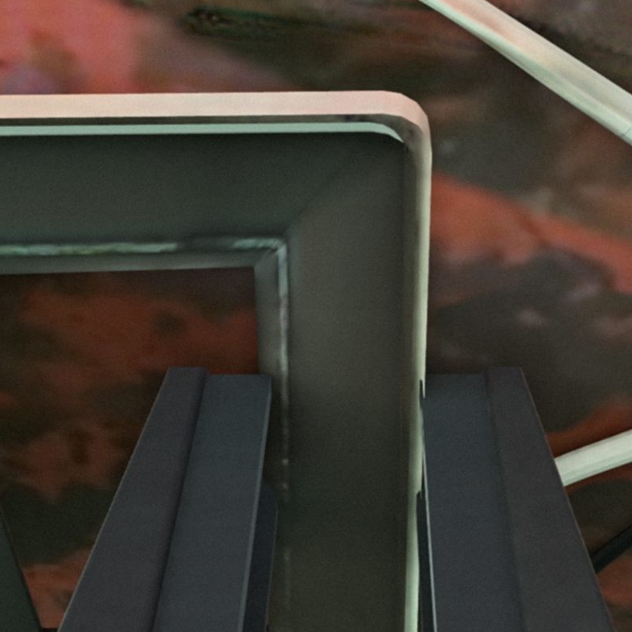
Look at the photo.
Q: If you measured from the camera, would point <282, 183> or point <335, 572> be closer?
A: Point <282, 183>
Q: please estimate depth for point <144, 131>
In mm, please.
A: 109 mm
Q: What distance is point <480, 423> from the camera at in mm?
A: 127 mm
Q: Can you tell how far point <10, 126> is from the camera in mm?
A: 112 mm
Q: How far back from the lens is point <196, 441> in mm?
A: 126 mm
